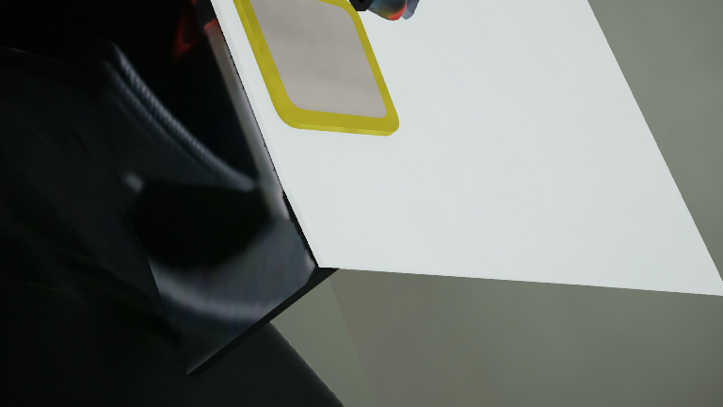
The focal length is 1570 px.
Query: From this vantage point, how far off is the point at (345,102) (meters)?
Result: 1.74
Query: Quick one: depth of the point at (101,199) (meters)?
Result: 1.78
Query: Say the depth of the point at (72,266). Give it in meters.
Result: 1.69
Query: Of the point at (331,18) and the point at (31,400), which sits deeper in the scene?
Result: point at (331,18)
